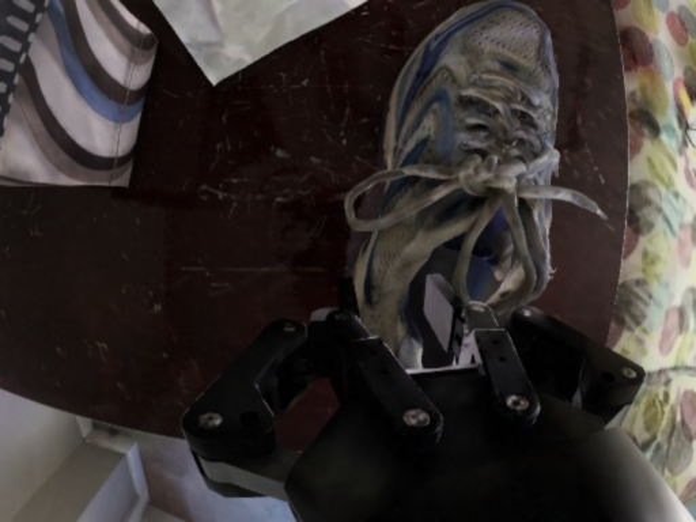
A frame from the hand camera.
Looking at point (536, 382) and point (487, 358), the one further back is point (536, 382).
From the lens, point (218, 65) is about 21cm away.
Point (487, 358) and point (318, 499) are 6cm apart.
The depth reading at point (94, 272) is 23cm.
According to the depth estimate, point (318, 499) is 6cm from the camera.
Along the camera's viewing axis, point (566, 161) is 24cm out.
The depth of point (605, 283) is 26cm.
